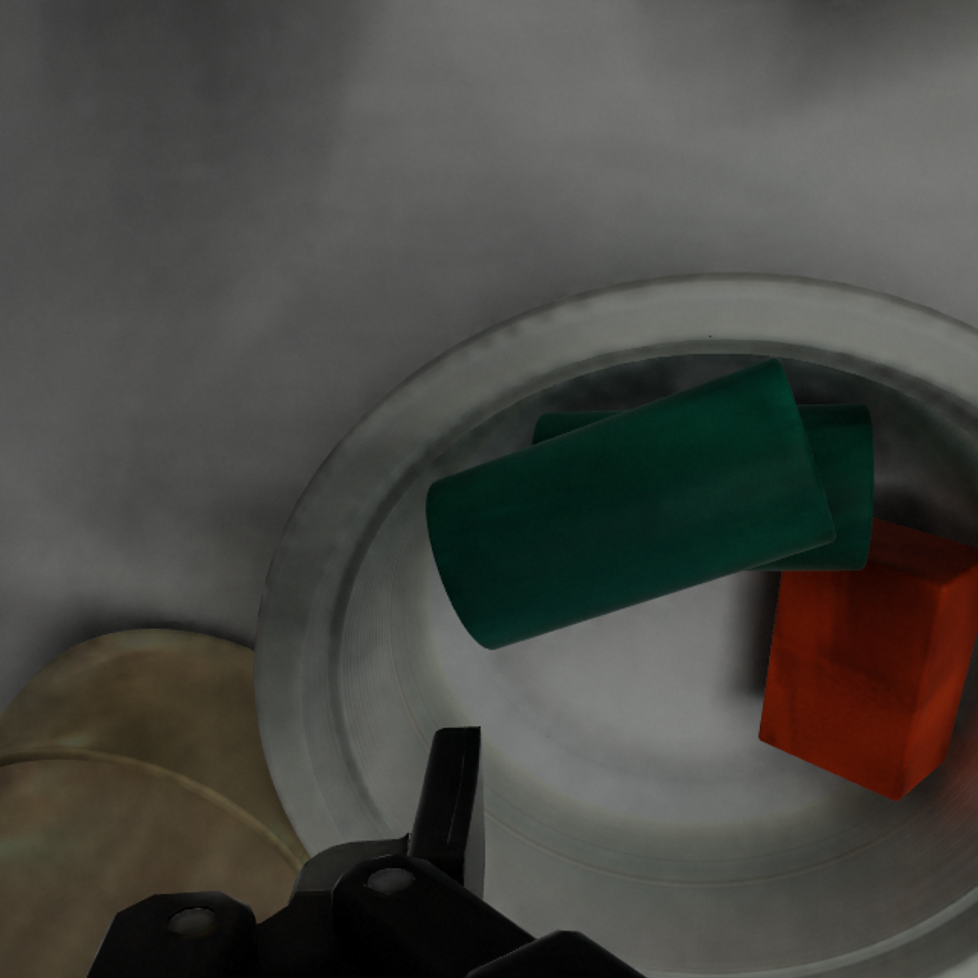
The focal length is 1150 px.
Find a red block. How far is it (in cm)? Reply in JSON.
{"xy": [842, 638], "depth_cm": 21.9}
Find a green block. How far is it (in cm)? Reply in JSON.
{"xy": [589, 502], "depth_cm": 17.4}
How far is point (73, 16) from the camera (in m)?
0.20
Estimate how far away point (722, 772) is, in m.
0.27
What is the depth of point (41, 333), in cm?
23.3
